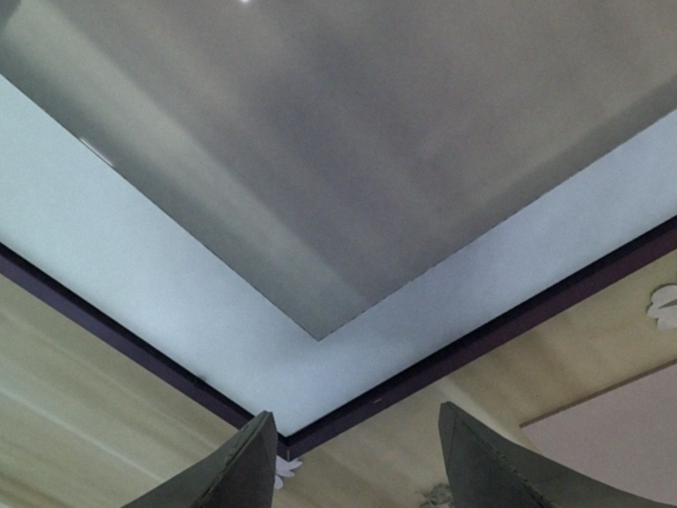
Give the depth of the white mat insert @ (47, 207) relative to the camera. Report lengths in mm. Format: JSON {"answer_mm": 160}
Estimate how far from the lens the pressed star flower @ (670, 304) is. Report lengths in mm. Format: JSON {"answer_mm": 199}
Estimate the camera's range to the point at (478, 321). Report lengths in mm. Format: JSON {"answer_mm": 183}
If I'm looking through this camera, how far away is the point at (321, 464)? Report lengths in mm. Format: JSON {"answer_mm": 266}
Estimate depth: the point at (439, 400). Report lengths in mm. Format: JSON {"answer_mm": 237}
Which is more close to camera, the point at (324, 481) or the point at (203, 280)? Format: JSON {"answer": "point at (203, 280)"}
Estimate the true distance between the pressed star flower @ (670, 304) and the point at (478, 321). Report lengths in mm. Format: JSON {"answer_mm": 83}
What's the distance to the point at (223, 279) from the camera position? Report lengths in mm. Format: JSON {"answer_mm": 174}
